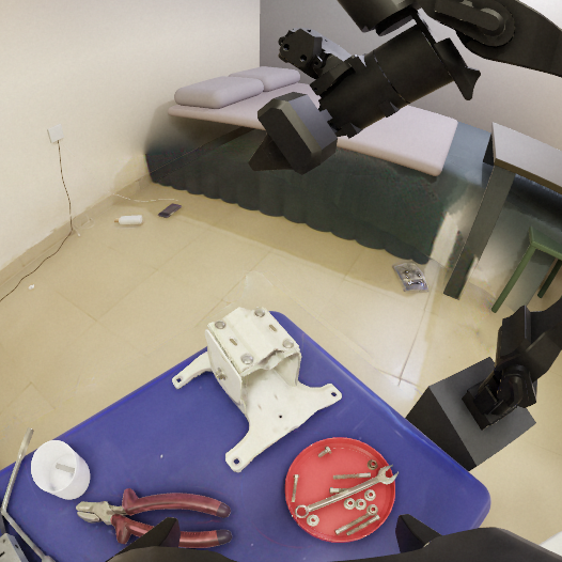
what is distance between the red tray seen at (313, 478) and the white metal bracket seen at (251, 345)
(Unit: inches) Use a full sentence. In the real scene, the red tray seen at (313, 478) and the white metal bracket seen at (251, 345) are separated by 6.9 inches, point to point.
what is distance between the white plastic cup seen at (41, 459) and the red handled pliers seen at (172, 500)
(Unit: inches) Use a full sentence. In the real scene, the white plastic cup seen at (41, 459) and the red handled pliers seen at (172, 500) are separated by 7.0 inches, point to point.
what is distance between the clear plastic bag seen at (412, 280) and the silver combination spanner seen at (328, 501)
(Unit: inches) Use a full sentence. In the real scene, the clear plastic bag seen at (412, 280) and the silver combination spanner seen at (328, 501) are separated by 57.2 inches, point to point.
